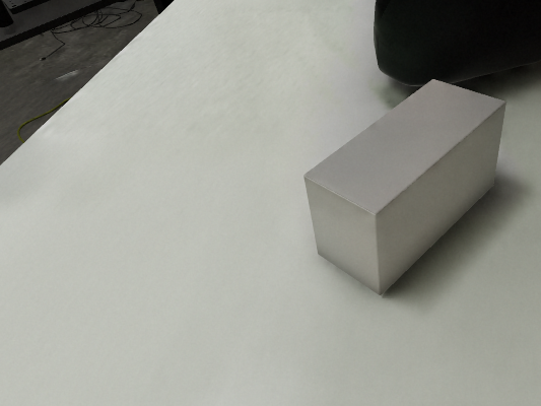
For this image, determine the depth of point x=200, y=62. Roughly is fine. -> 43 centimetres
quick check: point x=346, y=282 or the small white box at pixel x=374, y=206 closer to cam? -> the small white box at pixel x=374, y=206
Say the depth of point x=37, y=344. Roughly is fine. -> 24 centimetres
